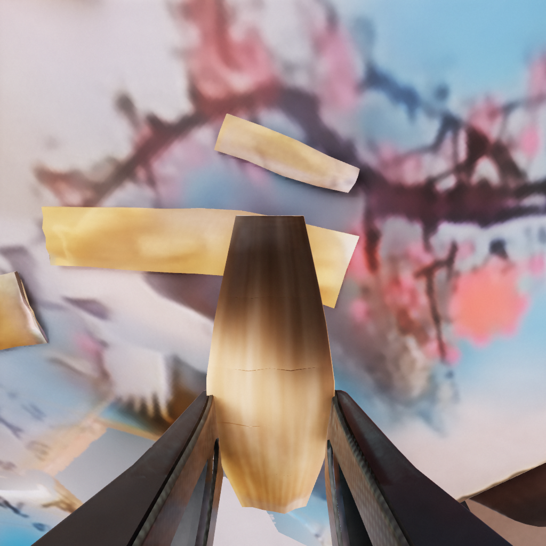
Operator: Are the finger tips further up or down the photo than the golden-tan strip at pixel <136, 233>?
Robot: down
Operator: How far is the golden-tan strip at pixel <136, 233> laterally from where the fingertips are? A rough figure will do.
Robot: left by 0.04 m
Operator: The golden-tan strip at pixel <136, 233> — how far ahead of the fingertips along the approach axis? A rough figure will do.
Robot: 0.04 m
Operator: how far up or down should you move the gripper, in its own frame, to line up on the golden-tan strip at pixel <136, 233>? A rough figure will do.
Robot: up by 0.04 m
